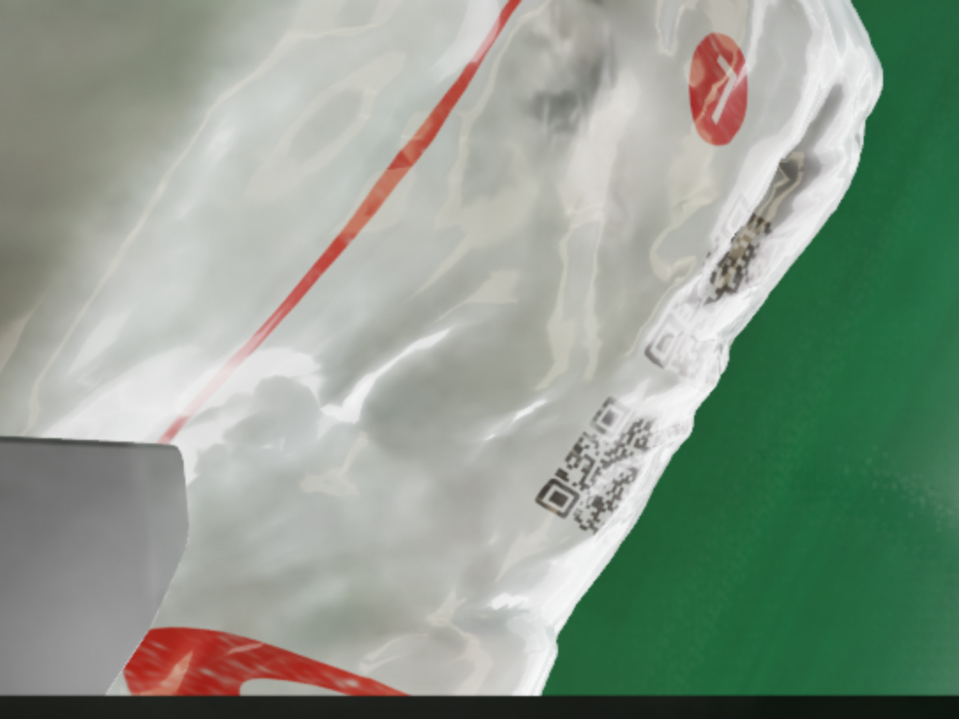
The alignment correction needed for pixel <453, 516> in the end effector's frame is 3 cm left and 6 cm down.
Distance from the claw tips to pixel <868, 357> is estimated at 30 cm.
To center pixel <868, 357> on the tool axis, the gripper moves 8 cm right and 7 cm down.
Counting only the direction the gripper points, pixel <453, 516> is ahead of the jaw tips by 13 cm.
